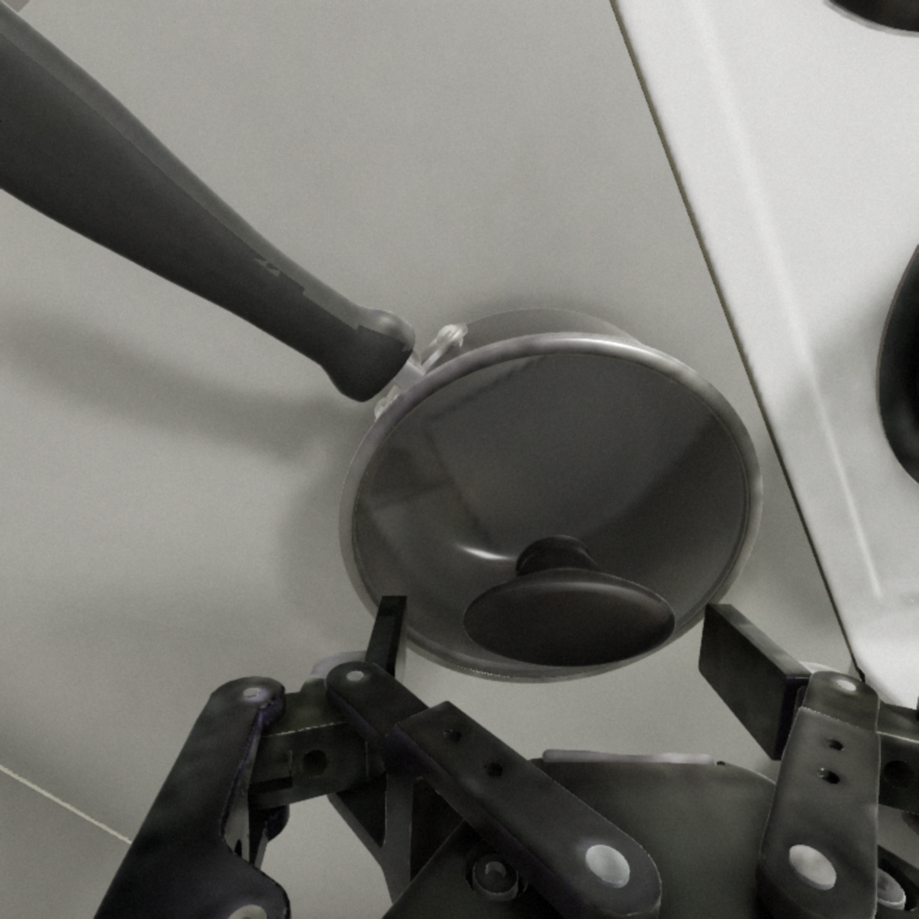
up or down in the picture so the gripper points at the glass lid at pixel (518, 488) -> up
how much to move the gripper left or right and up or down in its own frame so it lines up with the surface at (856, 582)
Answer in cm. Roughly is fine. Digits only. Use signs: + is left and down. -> (-21, 5)
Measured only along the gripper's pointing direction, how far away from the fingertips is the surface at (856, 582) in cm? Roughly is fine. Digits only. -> 13
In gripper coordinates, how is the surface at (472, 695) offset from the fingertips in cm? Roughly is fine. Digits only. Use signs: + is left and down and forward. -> (1, 14, 17)
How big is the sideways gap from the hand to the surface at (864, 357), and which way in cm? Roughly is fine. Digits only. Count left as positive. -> -17
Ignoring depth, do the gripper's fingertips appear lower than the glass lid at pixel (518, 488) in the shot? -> yes
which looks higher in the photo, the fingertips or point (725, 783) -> the fingertips
